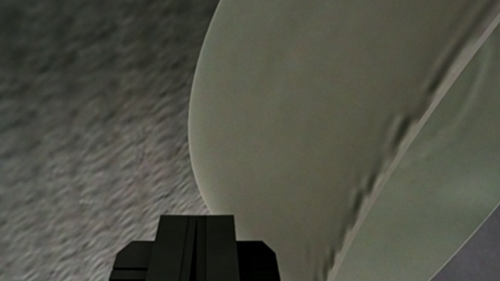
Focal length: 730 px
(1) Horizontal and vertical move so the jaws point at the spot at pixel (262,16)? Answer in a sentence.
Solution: Move 0.4 inches to the right and 1.8 inches up.
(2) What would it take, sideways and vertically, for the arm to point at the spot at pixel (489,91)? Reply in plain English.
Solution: 3.1 inches to the right and 0.5 inches up in the end effector's frame.
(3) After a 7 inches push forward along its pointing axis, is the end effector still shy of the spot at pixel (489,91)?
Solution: No.
